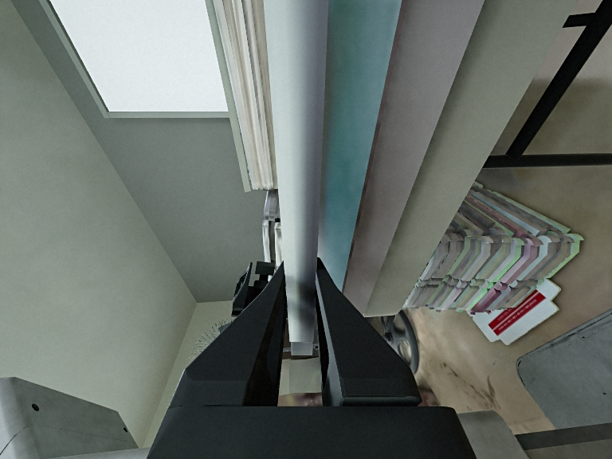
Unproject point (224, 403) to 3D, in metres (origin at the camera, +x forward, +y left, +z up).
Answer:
(0.047, 0.019, -0.041)

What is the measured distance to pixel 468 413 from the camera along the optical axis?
0.182 m

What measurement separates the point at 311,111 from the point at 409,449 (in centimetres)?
9.1

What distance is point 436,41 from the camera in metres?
0.071

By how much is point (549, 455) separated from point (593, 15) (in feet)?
1.634

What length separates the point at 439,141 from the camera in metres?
0.099

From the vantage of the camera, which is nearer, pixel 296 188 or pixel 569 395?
pixel 296 188

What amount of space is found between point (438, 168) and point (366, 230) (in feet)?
0.171

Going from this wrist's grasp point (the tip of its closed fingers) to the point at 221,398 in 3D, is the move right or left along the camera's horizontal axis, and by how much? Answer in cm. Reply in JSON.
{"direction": "left", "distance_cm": 1.7}

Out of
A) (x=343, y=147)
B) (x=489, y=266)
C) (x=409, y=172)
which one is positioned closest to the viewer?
(x=409, y=172)

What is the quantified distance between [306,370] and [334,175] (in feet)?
6.566

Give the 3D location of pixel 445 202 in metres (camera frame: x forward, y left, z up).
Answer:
(0.123, -0.087, 0.017)

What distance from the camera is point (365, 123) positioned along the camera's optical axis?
0.099 m

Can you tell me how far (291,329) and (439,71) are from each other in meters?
0.153

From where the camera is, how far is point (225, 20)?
1.217 feet

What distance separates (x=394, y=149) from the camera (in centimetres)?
9.4

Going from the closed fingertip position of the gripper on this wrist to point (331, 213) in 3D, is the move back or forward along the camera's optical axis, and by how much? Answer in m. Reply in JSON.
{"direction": "forward", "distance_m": 0.069}

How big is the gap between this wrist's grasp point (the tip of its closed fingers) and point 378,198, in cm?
6.2

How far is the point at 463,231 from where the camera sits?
0.512 meters

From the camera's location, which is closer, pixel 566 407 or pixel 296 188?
pixel 296 188

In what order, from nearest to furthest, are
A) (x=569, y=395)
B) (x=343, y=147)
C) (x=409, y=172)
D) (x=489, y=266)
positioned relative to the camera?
1. (x=409, y=172)
2. (x=343, y=147)
3. (x=569, y=395)
4. (x=489, y=266)

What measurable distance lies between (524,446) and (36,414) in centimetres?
44.8

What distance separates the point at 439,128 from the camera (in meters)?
0.095

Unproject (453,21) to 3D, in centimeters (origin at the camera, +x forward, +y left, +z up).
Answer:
(6.7, -5.1, 7.1)

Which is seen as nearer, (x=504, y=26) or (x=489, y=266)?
(x=504, y=26)

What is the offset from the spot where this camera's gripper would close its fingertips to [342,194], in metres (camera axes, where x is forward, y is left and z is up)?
(0.024, -0.030, 0.049)

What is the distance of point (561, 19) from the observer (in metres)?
0.075
